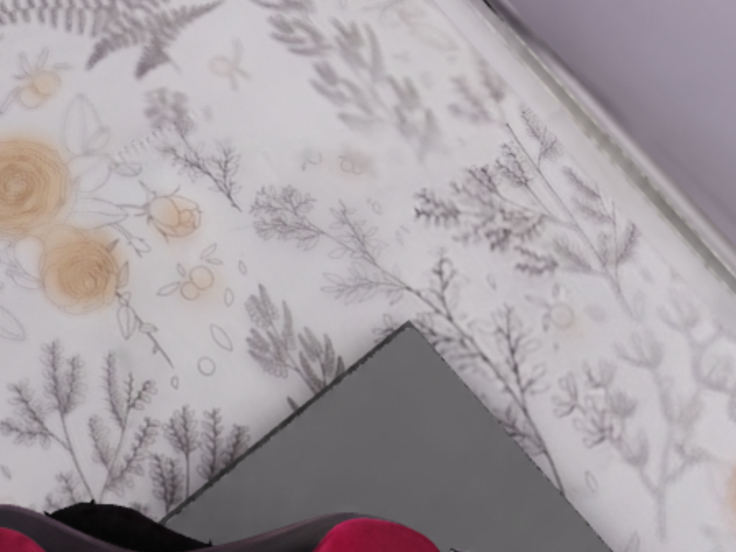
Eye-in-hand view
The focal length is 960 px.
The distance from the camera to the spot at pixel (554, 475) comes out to 33.2 cm.
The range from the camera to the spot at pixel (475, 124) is 37.6 cm.
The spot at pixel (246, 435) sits 32.0 cm from the camera.
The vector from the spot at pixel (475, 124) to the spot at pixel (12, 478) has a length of 21.2 cm.
